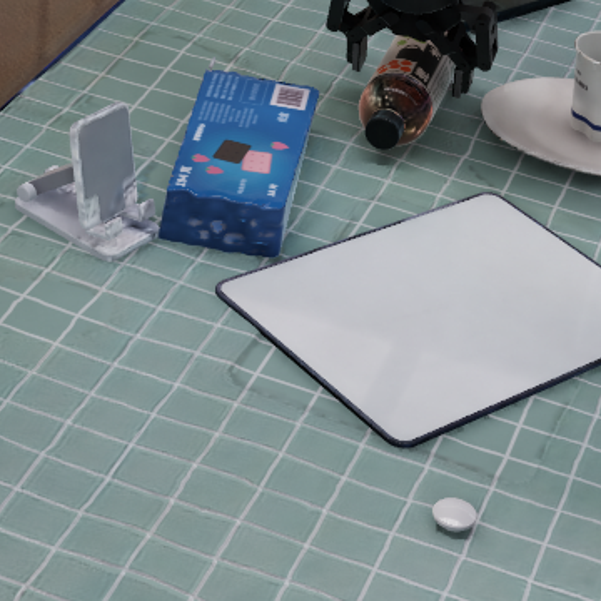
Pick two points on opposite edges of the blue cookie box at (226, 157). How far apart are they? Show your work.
Real size ≈ 9.6 cm
Opposite edges: (180, 146), (298, 176)
Size in pixels = √((298 - 180)² + (176 - 146)²) = 122 px
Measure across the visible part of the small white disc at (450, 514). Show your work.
Real size ≈ 3.0 cm
Opposite edges: (432, 514), (477, 514)
Size in pixels = 477 - 432 = 45 px
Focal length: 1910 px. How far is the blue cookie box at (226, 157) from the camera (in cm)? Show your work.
Depth = focal length · real size / size in pixels = 1910 · 9.6 / 122 = 150.3 cm
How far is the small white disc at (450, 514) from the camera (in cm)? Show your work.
Depth = focal length · real size / size in pixels = 1910 · 3.0 / 45 = 127.3 cm
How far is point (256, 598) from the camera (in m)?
1.165
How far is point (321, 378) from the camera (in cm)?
135.1
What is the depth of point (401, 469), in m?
1.290
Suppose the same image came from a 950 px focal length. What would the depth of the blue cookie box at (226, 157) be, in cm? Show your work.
Depth = focal length · real size / size in pixels = 950 · 9.6 / 122 = 74.8 cm
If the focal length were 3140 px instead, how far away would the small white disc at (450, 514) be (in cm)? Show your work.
Depth = focal length · real size / size in pixels = 3140 · 3.0 / 45 = 209.3 cm
